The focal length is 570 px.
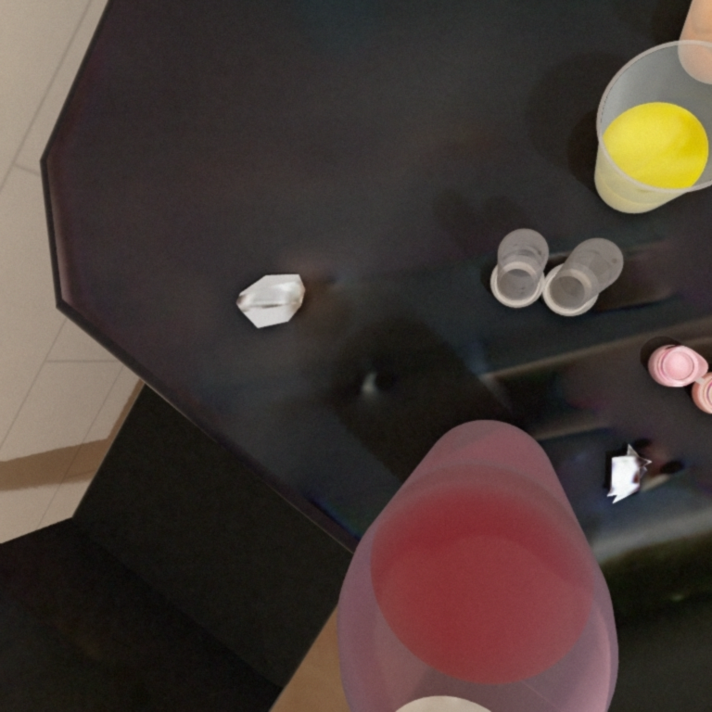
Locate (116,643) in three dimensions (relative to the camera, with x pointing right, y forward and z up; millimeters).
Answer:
(-259, 620, -311)

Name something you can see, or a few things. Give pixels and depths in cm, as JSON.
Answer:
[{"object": "small white wrapper", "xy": [619, 474], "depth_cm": 34.0}]

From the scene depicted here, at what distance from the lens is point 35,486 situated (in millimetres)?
959

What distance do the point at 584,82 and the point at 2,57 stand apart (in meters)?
0.521

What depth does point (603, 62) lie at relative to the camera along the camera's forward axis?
0.351 m

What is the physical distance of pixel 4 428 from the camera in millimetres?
816

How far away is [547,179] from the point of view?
0.358 metres

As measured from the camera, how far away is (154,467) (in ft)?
2.400

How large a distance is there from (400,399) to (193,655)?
478mm

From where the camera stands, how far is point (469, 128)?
37.0 centimetres

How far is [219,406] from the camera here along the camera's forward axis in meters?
0.413

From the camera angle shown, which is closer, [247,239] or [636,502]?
[636,502]

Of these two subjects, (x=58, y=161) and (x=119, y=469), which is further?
(x=119, y=469)

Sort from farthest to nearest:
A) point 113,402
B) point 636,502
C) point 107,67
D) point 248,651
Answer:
point 113,402 > point 248,651 > point 107,67 > point 636,502

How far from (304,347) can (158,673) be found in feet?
1.459

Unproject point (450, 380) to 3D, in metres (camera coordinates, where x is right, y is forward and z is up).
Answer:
(0.061, 0.373, -0.016)

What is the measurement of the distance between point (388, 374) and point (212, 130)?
21.8 centimetres

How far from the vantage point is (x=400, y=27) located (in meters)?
0.382
